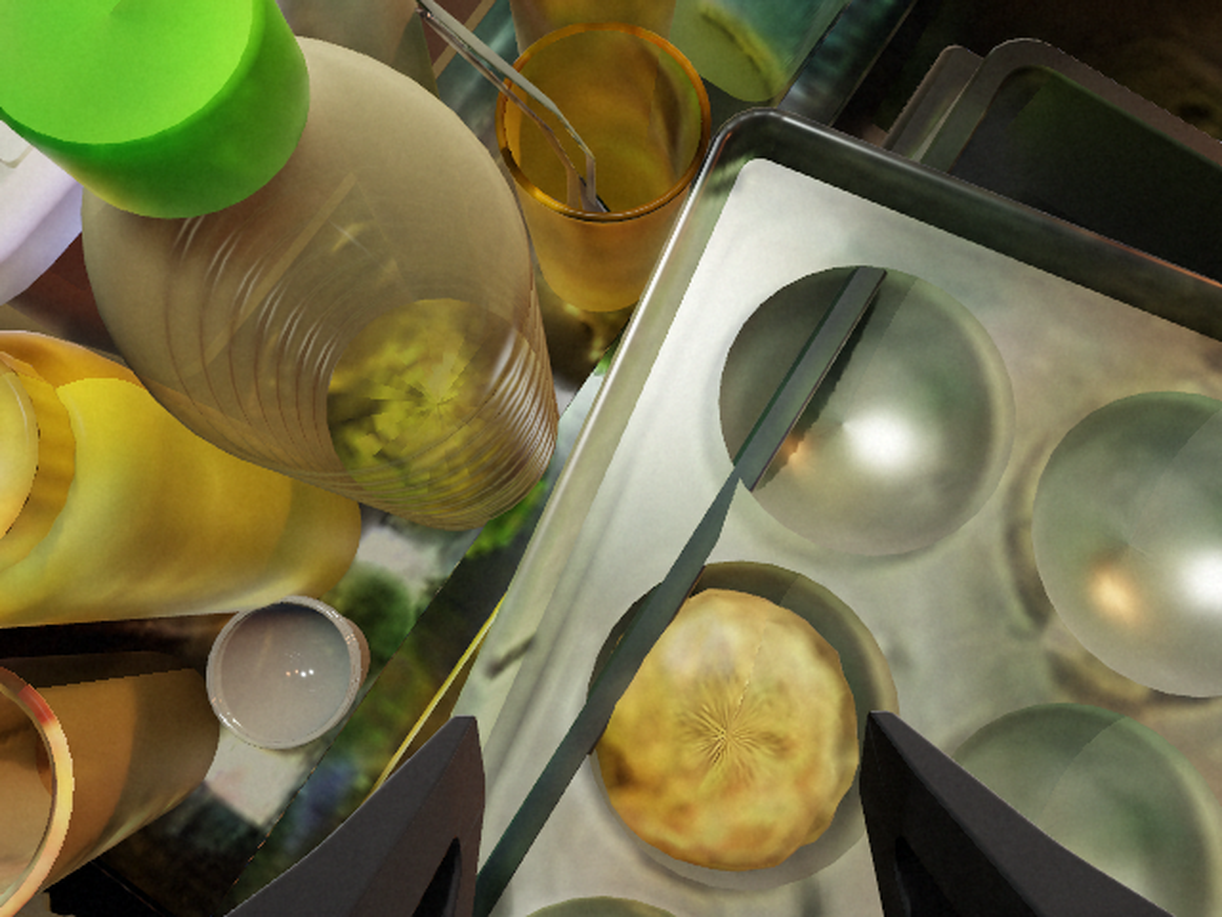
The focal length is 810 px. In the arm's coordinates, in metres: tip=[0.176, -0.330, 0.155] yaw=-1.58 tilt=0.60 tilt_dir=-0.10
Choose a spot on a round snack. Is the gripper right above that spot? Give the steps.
Round snack: at (774, 713)
Going straight down, the gripper lands at: (644, 693)
Gap right in the picture ≈ 0.026 m
Gap up in the picture ≈ -0.004 m
Picture right, in the arm's axes = (cos(yaw), sin(yaw)) = (cos(-1.58), sin(-1.58)) = (-0.009, -1.000)
Picture up, in the arm's axes = (-sin(yaw), cos(yaw)) = (1.000, -0.009)
Move = gap right × picture right + gap up × picture up = 0.026 × (-0.009, -1.000) + (-0.004) × (1.000, -0.009) = (-0.004, -0.026) m
New position = tip + move = (0.176, -0.330) + (-0.004, -0.026) = (0.172, -0.356) m
Length of the move = √((-0.004)² + (-0.026)²) = 0.026 m
Lined up (within 0.02 m)? 0.026 ≥ 0.02, so no
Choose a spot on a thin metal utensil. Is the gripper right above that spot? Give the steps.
Thin metal utensil: at (589, 186)
Going straight down, the gripper lands at: (644, 693)
Gap right in the picture ≈ -0.009 m
Gap up in the picture ≈ 0.157 m
Picture right, in the arm's axes = (cos(yaw), sin(yaw)) = (cos(-1.58), sin(-1.58)) = (-0.009, -1.000)
Picture up, in the arm's axes = (-sin(yaw), cos(yaw)) = (1.000, -0.009)
Move = gap right × picture right + gap up × picture up = -0.009 × (-0.009, -1.000) + 0.157 × (1.000, -0.009) = (0.157, 0.008) m
New position = tip + move = (0.176, -0.330) + (0.157, 0.008) = (0.333, -0.322) m
Length of the move = √(0.157² + 0.008²) = 0.157 m
Lined up (within 0.02 m)? 0.157 ≥ 0.02, so no
